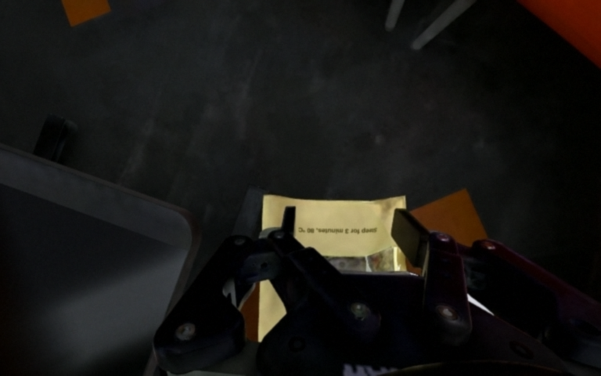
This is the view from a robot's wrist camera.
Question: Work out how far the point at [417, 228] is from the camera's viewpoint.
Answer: approx. 13.0 cm

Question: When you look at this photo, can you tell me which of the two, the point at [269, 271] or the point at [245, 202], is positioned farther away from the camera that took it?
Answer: the point at [245, 202]

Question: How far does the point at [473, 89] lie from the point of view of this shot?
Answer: approx. 92.6 cm

